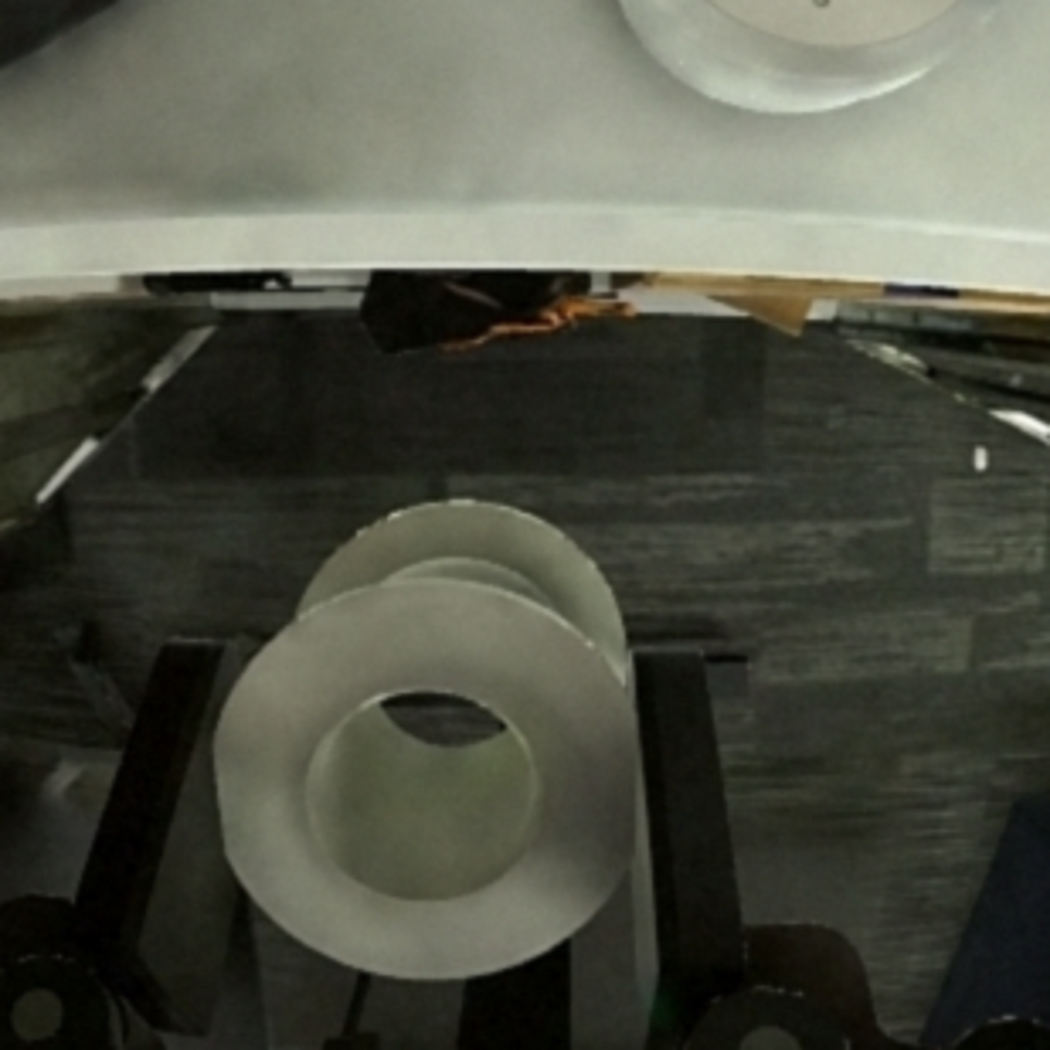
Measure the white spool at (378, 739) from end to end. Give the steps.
Actual size ≈ 4.0 cm
Opposite edges: (214, 739), (634, 739)
Size in pixels = 634 - 214 = 420 px
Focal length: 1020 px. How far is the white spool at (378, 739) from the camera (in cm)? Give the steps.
Depth = focal length * actual size / size in pixels = 1020 * 4.0 / 420 = 9.7 cm
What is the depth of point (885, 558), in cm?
157.8
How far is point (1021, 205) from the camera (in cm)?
15.3
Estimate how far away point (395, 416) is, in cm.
153.6
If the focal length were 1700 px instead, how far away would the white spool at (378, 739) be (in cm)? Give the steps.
Depth = focal length * actual size / size in pixels = 1700 * 4.0 / 420 = 16.2 cm
